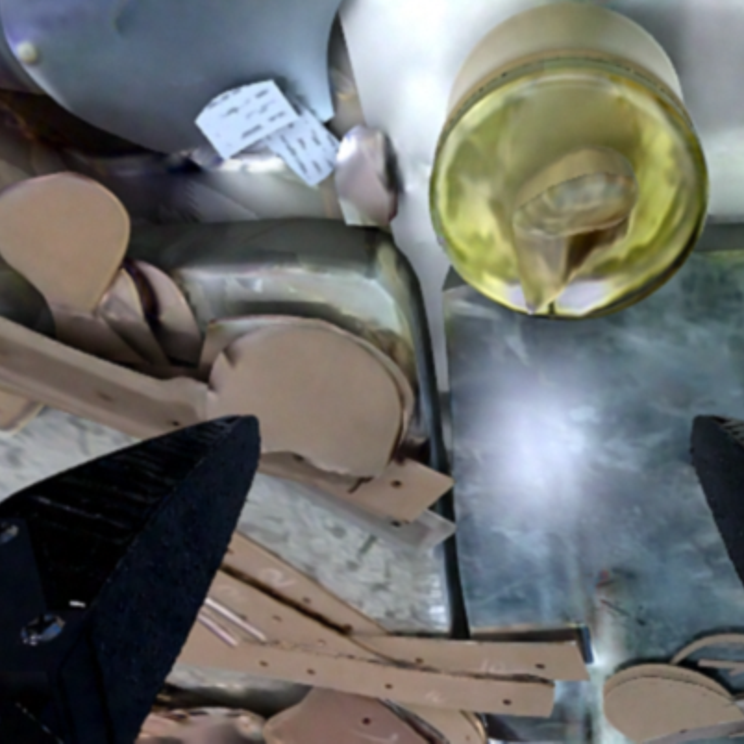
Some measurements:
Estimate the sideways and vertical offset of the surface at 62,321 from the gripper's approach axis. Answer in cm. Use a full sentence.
To line the gripper up with the surface at 62,321 in its own frame, it should move 16.7 centimeters to the left and 3.2 centimeters down.
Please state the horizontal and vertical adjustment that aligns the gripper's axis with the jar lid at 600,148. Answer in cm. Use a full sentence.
In gripper coordinates, pointing the fingers straight at the jar lid at 600,148 calls for a shift of 3.4 centimeters to the right and 5.1 centimeters up.
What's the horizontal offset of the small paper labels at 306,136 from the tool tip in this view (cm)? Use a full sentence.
Laterally, the small paper labels at 306,136 lies away from the gripper tips by 6.7 centimeters to the left.
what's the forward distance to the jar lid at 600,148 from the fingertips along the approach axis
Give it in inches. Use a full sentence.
The approach depth from the fingertips to the jar lid at 600,148 is about 1.8 inches.
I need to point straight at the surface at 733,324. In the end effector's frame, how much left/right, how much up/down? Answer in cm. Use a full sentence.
The in-plane displacement from the gripper axis to the surface at 733,324 amounts to 10.4 centimeters to the right and 3.2 centimeters down.
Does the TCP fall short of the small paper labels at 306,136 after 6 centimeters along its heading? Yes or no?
yes
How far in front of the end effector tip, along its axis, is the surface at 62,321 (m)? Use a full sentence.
Measured along the approach axis, the fingertips are short of the surface at 62,321 by 0.126 meters.
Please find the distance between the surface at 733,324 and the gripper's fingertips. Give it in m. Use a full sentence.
The separation between the fingertips and the surface at 733,324 measures 0.162 meters.
